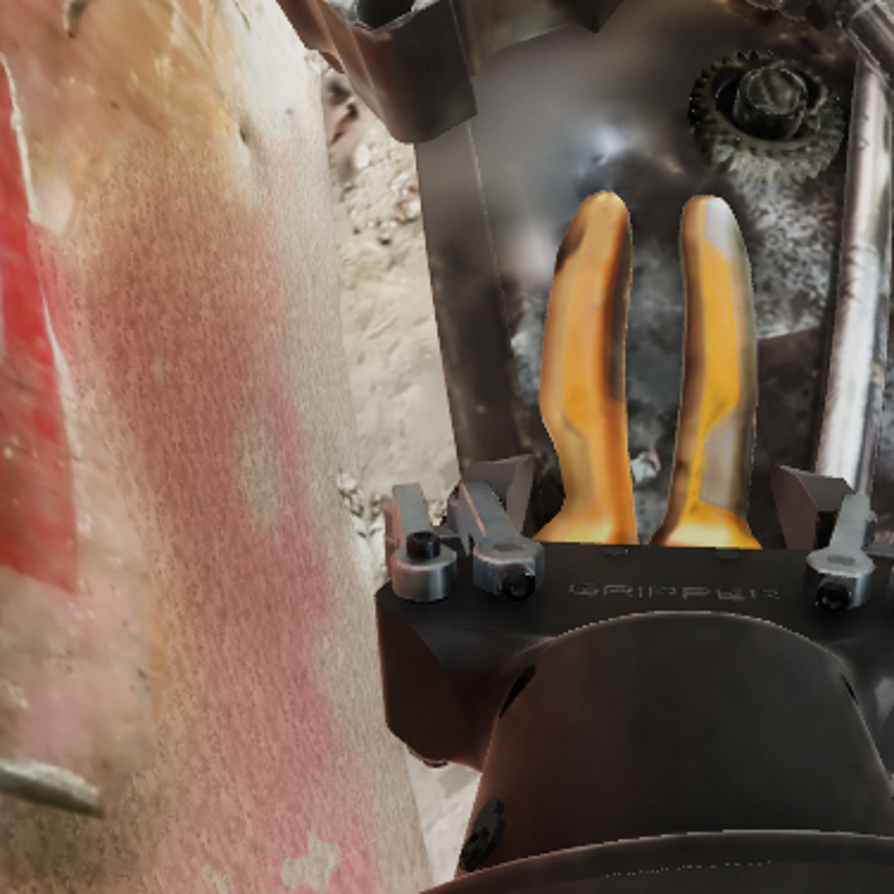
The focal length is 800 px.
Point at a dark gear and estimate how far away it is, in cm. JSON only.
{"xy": [797, 148], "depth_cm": 25.3}
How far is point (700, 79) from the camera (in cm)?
26.2
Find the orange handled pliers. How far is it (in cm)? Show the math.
Location: (581, 303)
Endpoints: (542, 367), (625, 367)
Span in the image = 625 - 542 = 83 px
Physical span ≈ 2.4 cm
Distance = focal length * physical span / span in the image = 800 * 2.4 / 83 = 23.1 cm
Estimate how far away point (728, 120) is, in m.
0.261
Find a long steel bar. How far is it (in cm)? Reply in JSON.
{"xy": [850, 372], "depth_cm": 22.4}
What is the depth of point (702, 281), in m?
0.233
